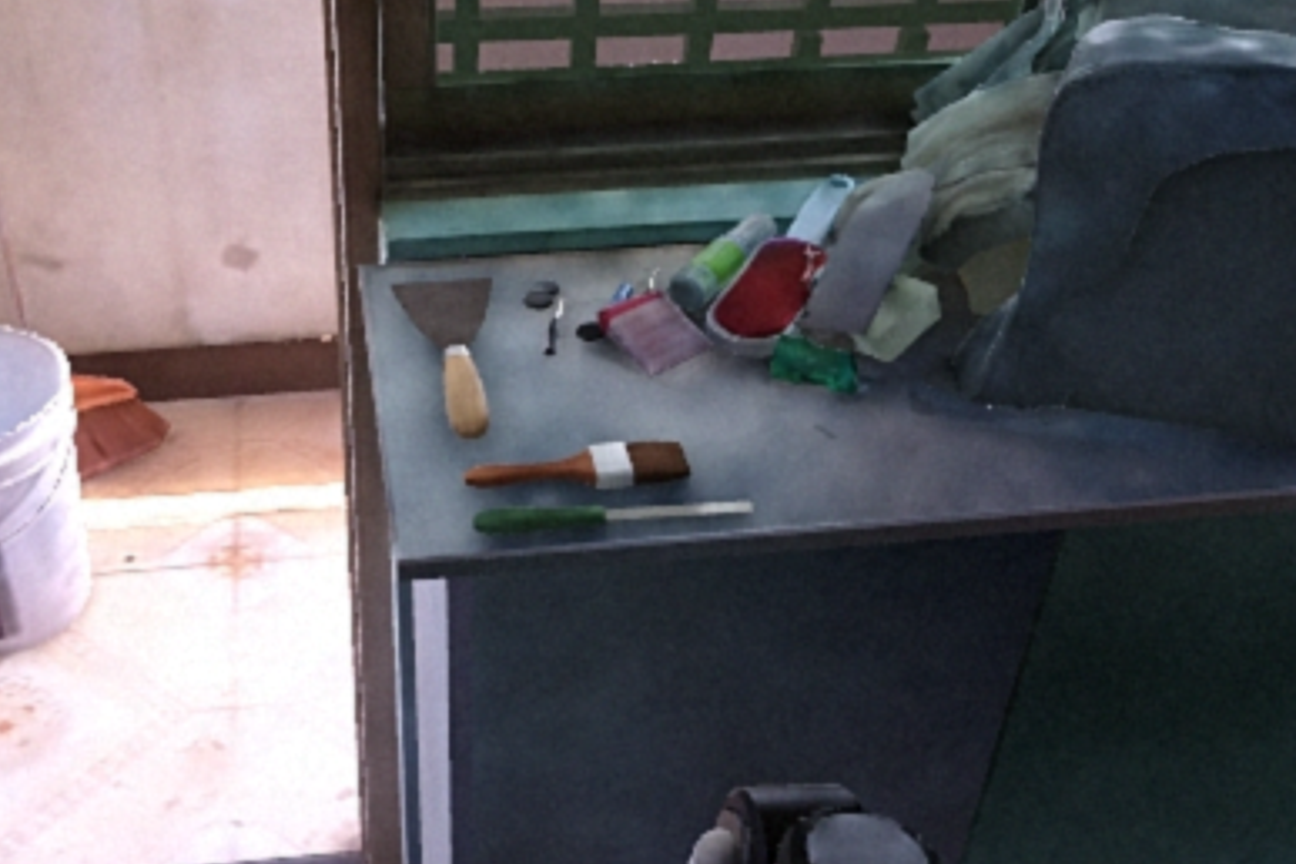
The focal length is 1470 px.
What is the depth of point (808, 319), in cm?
100.7
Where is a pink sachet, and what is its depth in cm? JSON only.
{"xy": [661, 346], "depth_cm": 101.8}
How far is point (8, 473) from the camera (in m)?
1.880
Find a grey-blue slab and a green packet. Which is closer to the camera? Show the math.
Grey-blue slab: pixel (1170, 155), depth ≈ 83.6 cm
Green packet: pixel (788, 356), depth ≈ 99.0 cm
Depths: 83.6 < 99.0
Closer: grey-blue slab
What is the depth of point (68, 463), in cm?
198.9
